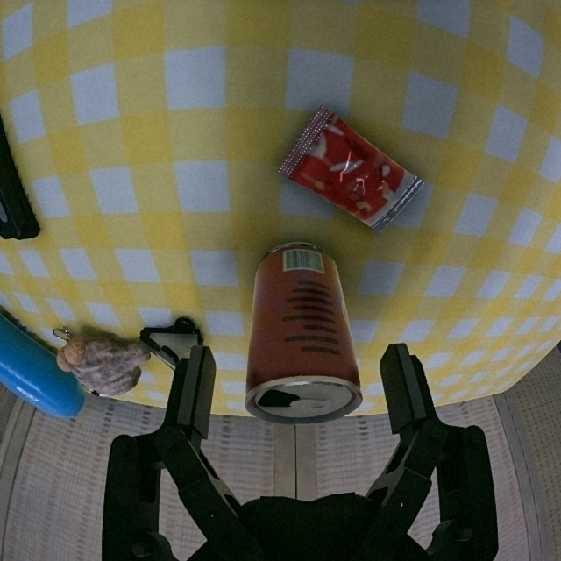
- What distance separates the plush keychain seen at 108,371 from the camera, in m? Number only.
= 0.202
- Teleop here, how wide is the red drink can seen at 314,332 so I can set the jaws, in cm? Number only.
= 4.6
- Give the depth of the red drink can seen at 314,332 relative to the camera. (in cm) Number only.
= 10.8
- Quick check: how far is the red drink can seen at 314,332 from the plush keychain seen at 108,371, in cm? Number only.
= 19.9
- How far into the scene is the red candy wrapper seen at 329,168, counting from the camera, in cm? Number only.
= 11.0
